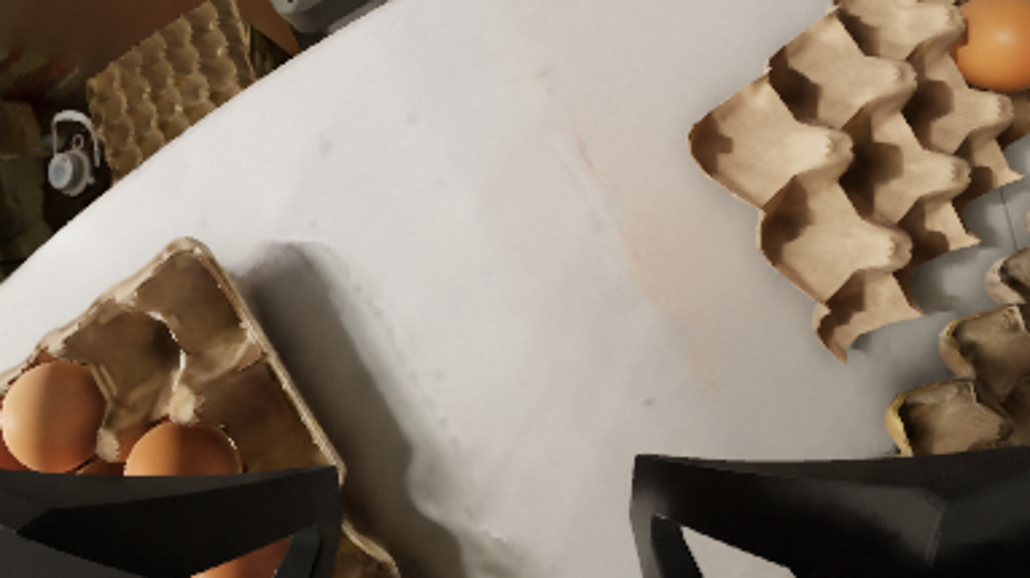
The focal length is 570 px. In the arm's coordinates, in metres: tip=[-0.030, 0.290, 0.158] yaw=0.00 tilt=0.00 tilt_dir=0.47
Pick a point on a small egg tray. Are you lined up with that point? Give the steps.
Small egg tray: pixel (1017, 396)
Where the gripper would land: (487, 347)
Error right in the picture: about 0.286 m
Error up in the picture: about -0.043 m
Picture right, in the arm's axes = (cos(yaw), sin(yaw)) = (cos(0.00), sin(0.00)) = (1.000, 0.000)
Picture up, in the arm's axes = (-sin(yaw), cos(yaw)) = (0.000, 1.000)
Move = error right * picture right + error up * picture up = 0.286 * (1.000, 0.000) + (-0.043) * (0.000, 1.000) = (0.286, -0.043) m
Goal = tip + move = (-0.030, 0.290) + (0.286, -0.043) = (0.256, 0.247) m
Length of the move = sqrt(0.286^2 + (-0.043)^2) = 0.289 m
Lined up (within 0.02 m)? 0.289 >= 0.02, so no
